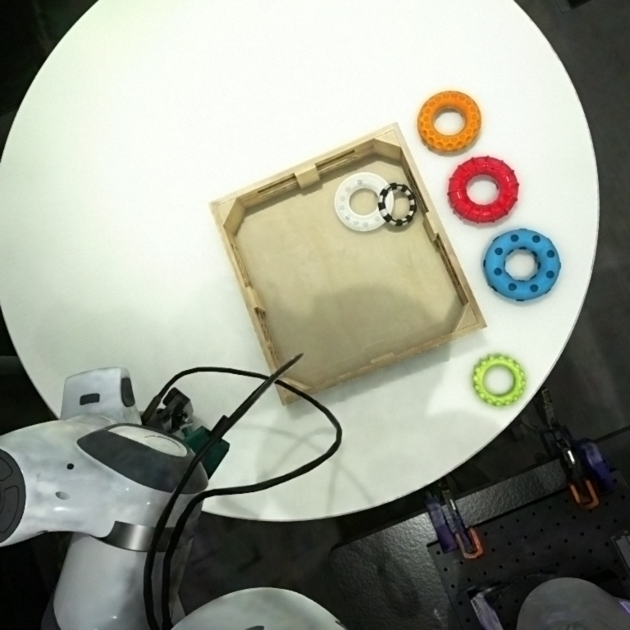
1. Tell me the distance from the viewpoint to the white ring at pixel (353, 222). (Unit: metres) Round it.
0.70 m.
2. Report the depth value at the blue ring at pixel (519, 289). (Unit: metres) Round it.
0.66 m.
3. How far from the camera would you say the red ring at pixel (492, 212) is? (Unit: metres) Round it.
0.68 m.
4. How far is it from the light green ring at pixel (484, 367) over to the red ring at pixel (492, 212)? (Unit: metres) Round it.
0.21 m.
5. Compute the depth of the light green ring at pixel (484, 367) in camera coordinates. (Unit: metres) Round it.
0.67 m.
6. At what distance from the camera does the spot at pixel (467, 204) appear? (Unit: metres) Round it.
0.68 m.
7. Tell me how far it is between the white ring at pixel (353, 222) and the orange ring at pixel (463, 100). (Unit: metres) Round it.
0.23 m.
